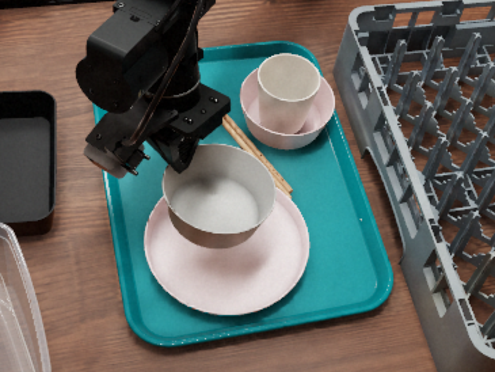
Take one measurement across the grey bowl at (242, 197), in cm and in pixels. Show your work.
Actual size ≈ 11.9 cm
Edge pixels: (172, 222), (266, 167)
Size in the image = √((266 − 172)² + (222 − 167)²) = 109 px
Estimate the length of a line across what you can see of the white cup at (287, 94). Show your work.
Actual size ≈ 7.0 cm
Edge pixels: (258, 94), (315, 94)
Size in the image = 315 − 258 = 57 px
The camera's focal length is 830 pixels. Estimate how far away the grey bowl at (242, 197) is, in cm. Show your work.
Depth = focal length × actual size ÷ size in the image = 830 × 11.9 ÷ 109 = 90.6 cm
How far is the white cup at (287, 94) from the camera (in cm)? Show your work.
Depth = focal length × actual size ÷ size in the image = 830 × 7.0 ÷ 57 = 101.9 cm
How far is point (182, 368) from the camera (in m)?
0.869
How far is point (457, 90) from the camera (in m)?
1.115
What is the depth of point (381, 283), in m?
0.946
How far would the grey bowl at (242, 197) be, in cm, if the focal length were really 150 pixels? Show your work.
Depth = focal length × actual size ÷ size in the image = 150 × 11.9 ÷ 109 = 16.4 cm
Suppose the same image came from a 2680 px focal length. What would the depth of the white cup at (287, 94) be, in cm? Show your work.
Depth = focal length × actual size ÷ size in the image = 2680 × 7.0 ÷ 57 = 329.1 cm
